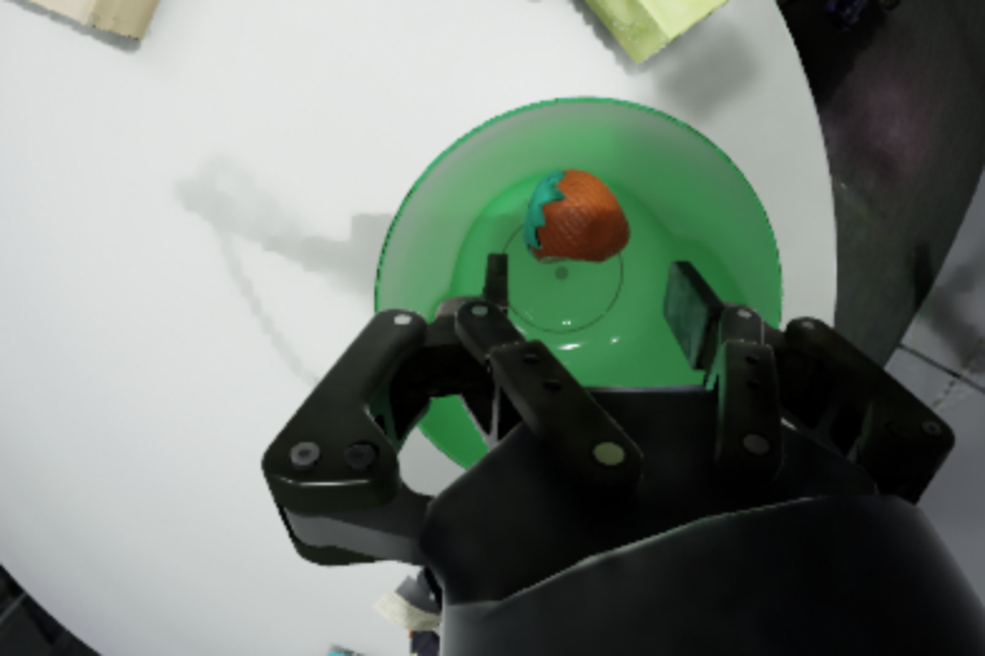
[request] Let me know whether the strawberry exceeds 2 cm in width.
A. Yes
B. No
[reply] A
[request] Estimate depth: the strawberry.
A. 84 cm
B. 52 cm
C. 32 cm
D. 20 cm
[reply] D
